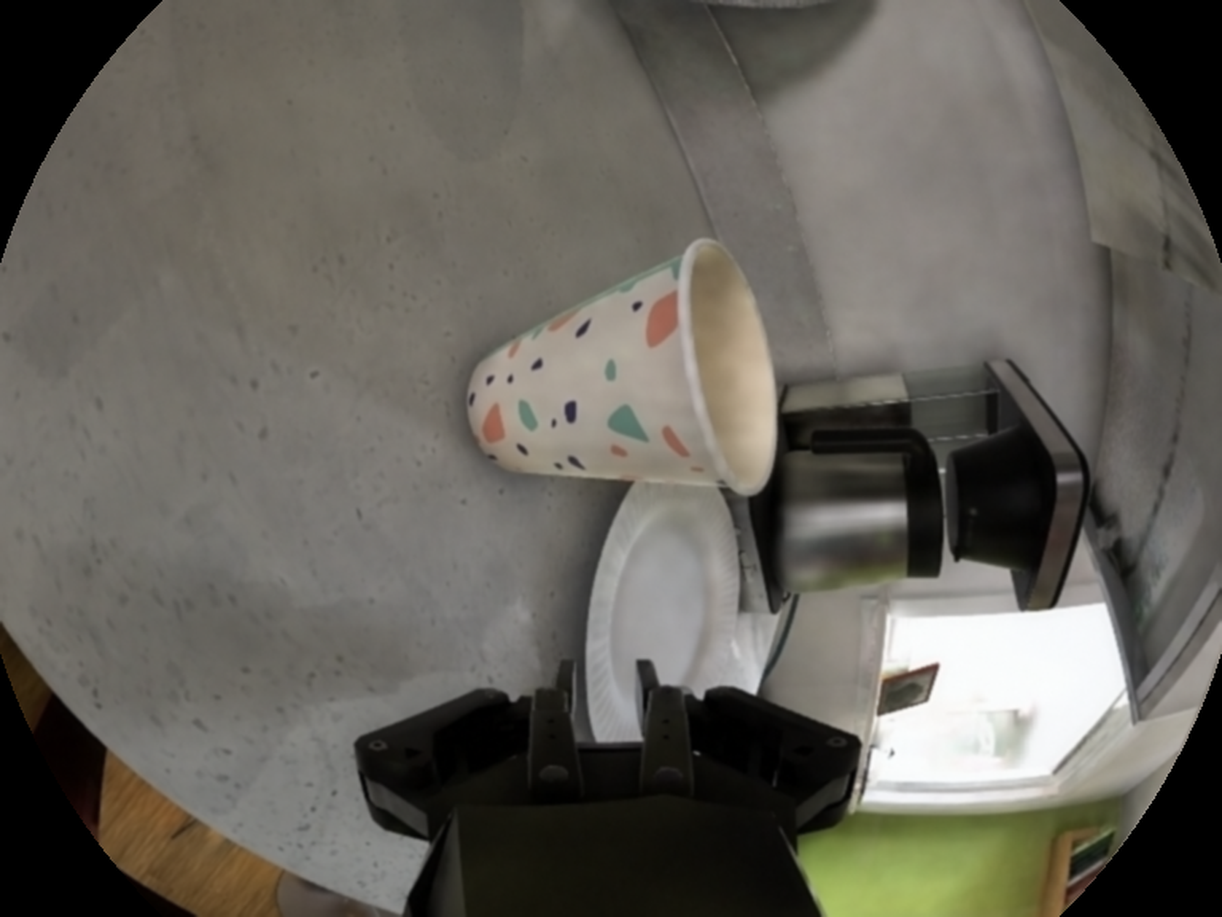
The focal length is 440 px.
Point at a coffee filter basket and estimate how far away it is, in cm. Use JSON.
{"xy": [1001, 527], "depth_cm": 27.3}
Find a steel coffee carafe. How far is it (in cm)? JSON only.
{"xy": [869, 529], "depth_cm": 34.5}
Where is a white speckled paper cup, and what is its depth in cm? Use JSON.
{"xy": [686, 406], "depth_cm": 11.5}
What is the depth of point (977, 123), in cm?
26.4
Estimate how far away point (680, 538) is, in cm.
33.2
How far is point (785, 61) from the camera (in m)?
0.331
